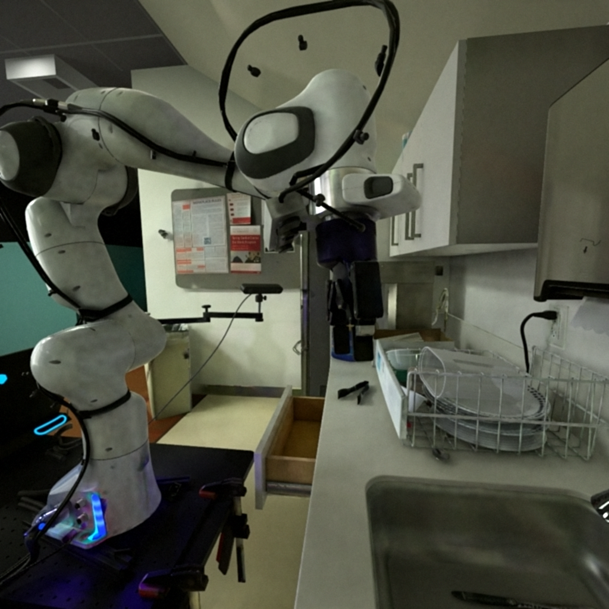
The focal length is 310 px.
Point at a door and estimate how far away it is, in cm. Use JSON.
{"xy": [396, 235], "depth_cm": 151.4}
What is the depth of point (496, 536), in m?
0.61
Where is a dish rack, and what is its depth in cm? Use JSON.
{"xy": [384, 368], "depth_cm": 93.9}
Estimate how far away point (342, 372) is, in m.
1.24
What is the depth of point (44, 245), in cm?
53.3
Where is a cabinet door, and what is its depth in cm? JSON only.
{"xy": [441, 190], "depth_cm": 81.7}
